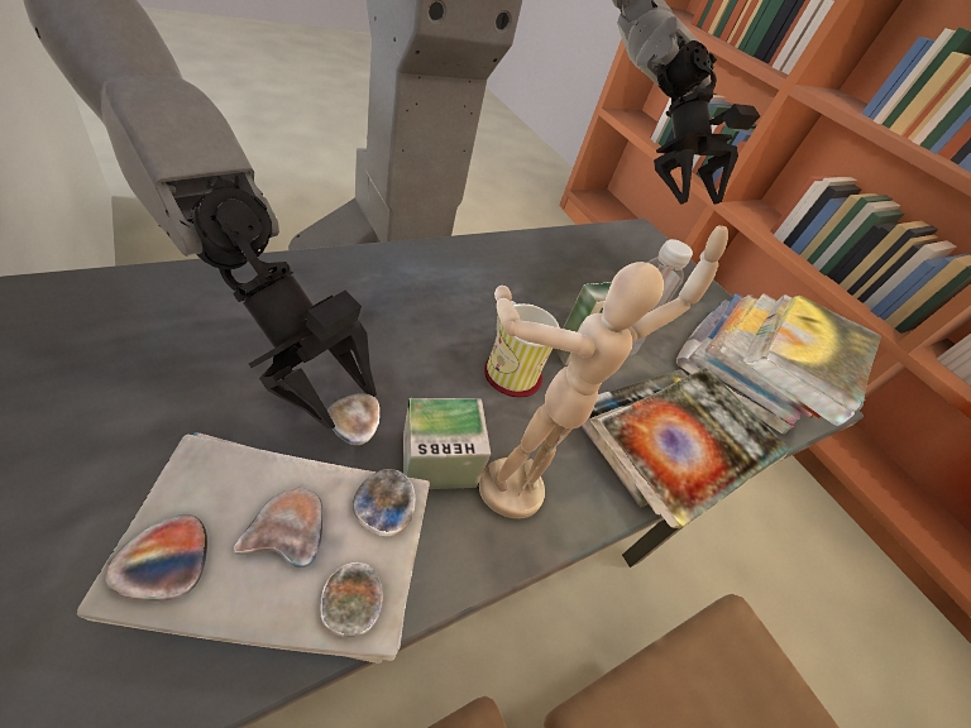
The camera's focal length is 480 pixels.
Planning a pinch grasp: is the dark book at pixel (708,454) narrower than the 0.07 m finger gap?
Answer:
nope
